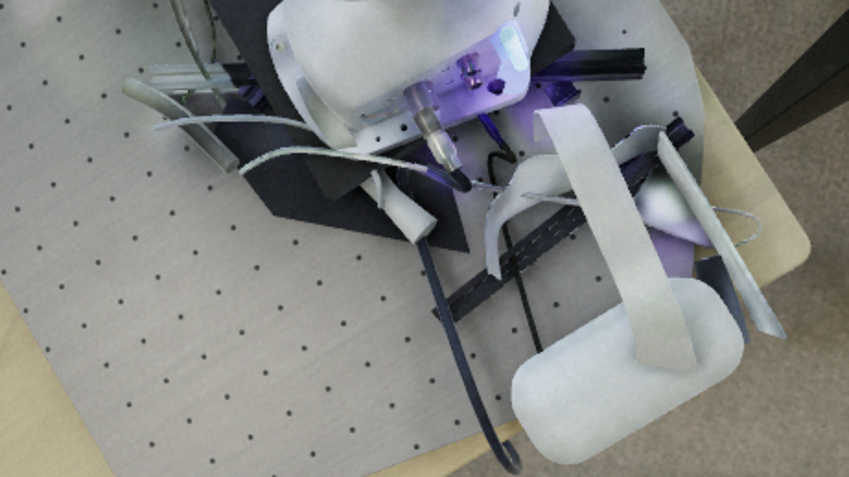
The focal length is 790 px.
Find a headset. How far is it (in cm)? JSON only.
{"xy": [656, 367], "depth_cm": 54.5}
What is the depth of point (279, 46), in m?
0.622
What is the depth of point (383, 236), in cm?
66.2
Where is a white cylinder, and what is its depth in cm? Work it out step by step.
Position in the image: (411, 212)
Opposite edges: (383, 190), (427, 234)
Apparent size = sqrt((427 - 383)^2 + (234 - 190)^2) = 62 px
True size: about 5.0 cm
Distance from the camera = focal length * true size / apparent size = 790 * 5.0 / 62 = 63.7 cm
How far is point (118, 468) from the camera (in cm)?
69.2
